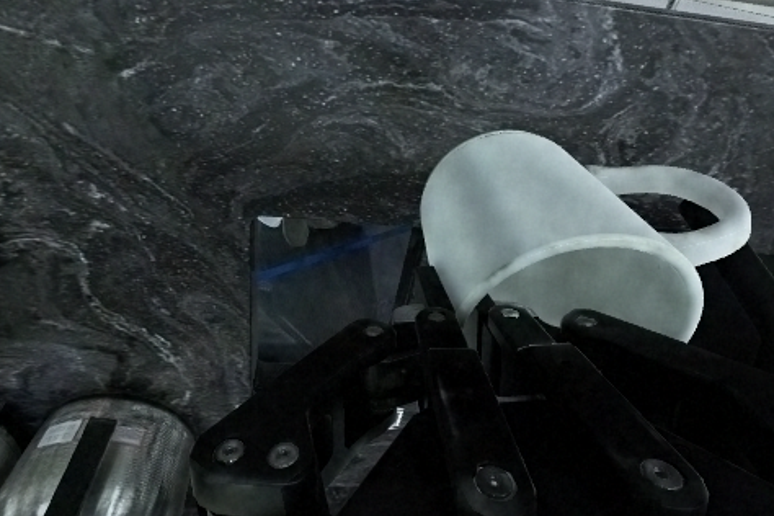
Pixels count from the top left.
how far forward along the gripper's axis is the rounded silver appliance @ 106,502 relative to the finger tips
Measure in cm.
14.5 cm
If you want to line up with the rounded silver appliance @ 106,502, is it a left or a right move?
Left
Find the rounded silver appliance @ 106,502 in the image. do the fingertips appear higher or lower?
Higher
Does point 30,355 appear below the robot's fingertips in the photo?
Yes
